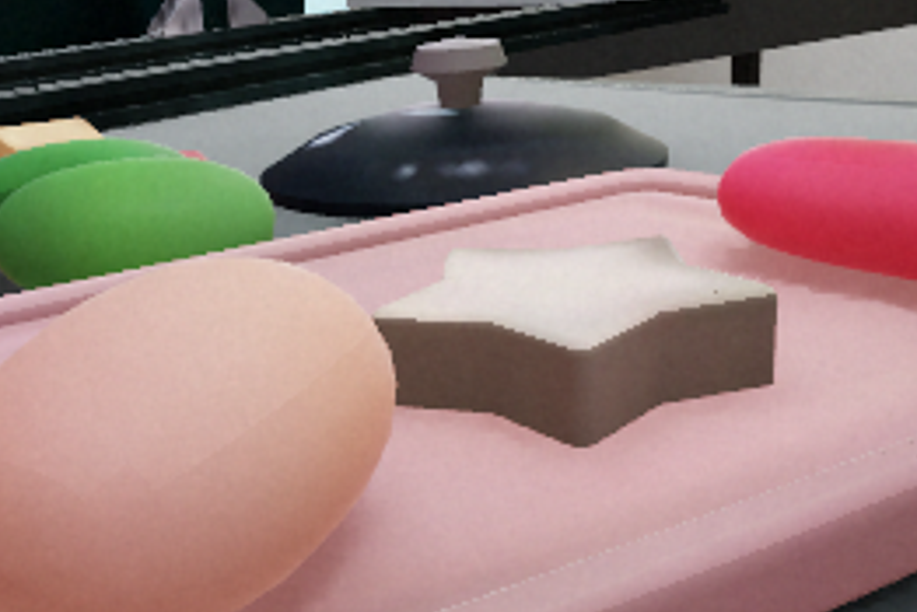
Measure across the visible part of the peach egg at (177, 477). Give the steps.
Real size ≈ 3.3 cm
Endpoints: (87, 297), (243, 608)
Size in pixels = √((243 − 87)² + (608 − 297)²) = 348 px
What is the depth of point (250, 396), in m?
0.108
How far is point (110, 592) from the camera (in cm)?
10.1
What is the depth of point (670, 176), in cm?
28.2
